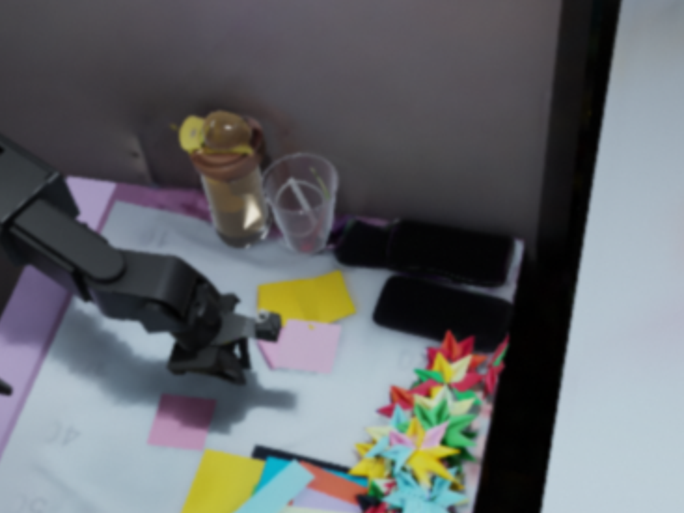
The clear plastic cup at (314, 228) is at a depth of 1.48 metres.
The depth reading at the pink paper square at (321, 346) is 1.45 metres.
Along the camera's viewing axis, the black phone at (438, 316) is 1.45 metres out.
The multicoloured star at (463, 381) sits 1.38 metres from the camera.
